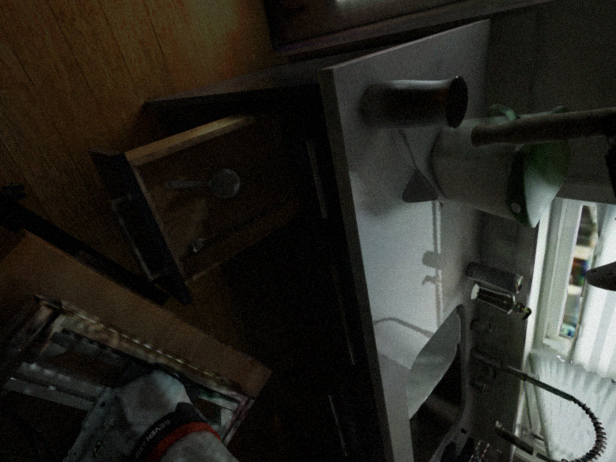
How do the metal container located at x=430, y=101 and the cabinet located at x=313, y=364 compare, which is closer to the camera?
Answer:
the metal container
Report the depth value at the soap bottle located at x=507, y=303. Round it.
Answer:
46 inches
what is distance of the open wooden drawer located at x=233, y=142 to the camera
Round it.
Answer:
32 inches
Check whether the distance from the camera to the beige tapered cylinder located at x=588, y=125 is below 37 inches.
Answer:
yes
